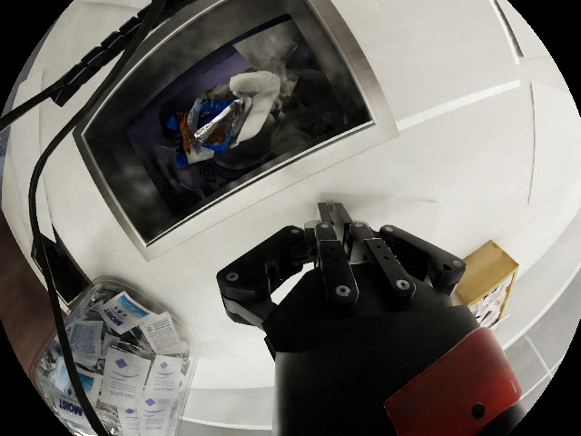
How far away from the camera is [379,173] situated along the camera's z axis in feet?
0.533

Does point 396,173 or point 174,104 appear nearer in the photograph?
point 396,173

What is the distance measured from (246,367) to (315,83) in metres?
0.497

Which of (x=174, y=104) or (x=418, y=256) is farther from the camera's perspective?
(x=174, y=104)

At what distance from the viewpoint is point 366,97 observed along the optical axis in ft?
0.445

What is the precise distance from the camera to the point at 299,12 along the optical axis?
13.2 centimetres

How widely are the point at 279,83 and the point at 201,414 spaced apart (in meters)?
0.705

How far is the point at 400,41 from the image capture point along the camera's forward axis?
0.368 ft

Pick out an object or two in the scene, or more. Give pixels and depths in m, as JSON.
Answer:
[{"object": "discarded snack bag", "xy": [198, 124], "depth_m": 0.289}]

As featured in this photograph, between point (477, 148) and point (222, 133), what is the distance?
0.343 m

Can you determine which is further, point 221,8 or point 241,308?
point 221,8

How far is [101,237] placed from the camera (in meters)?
0.195

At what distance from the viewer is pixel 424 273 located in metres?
0.108

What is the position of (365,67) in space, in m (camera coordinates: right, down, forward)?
(0.057, -0.114, 0.125)

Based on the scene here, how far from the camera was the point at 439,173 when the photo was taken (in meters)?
0.160

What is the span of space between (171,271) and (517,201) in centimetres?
45.7

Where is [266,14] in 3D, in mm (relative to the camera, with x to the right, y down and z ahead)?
(-25, -211, 147)

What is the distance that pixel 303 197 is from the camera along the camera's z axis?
0.567 ft
